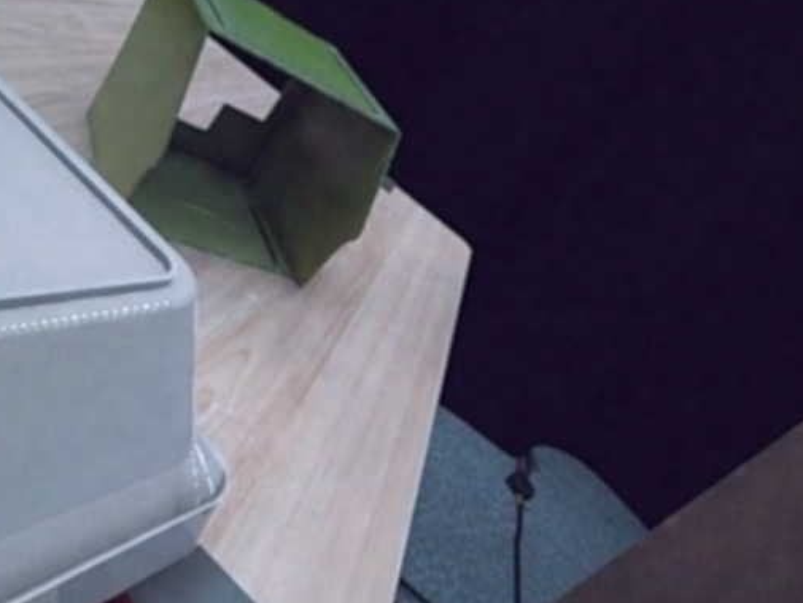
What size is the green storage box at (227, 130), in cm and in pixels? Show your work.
Physical size: about 19.2 cm
Edge pixels: (114, 61), (368, 216)
Size in pixels = sqrt((368 - 114)^2 + (216 - 61)^2) = 298 px
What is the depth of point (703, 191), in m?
1.533
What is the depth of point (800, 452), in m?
0.409
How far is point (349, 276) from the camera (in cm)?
54.9
